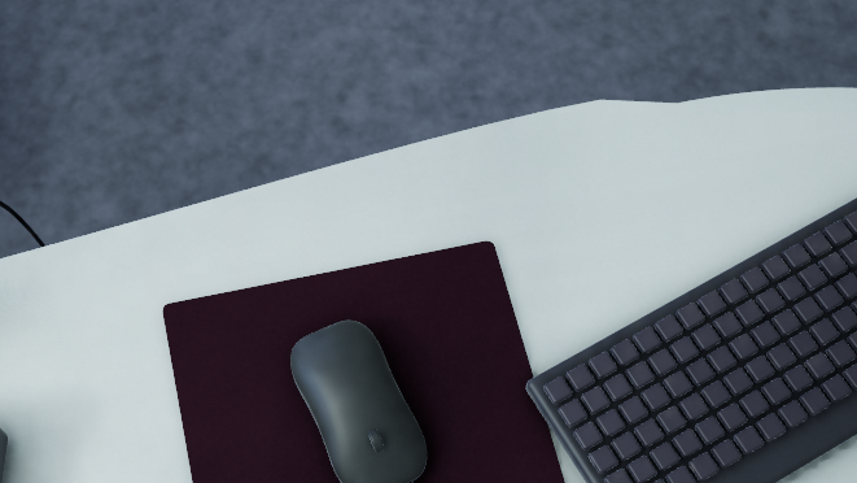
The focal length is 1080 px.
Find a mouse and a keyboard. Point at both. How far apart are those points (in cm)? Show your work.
Mouse: pixel (332, 391), depth ≈ 75.8 cm
Keyboard: pixel (737, 368), depth ≈ 78.3 cm
Difference in the image plane ≈ 29.2 cm
Depth difference = 78.3 − 75.8 = 2.5 cm
Distance = √(difference in the image plane² + depth difference²) = √(29.2² + 2.5²) = 29.3 cm
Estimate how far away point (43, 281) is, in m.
0.840
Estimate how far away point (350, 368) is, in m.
0.762
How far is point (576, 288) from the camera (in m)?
0.827
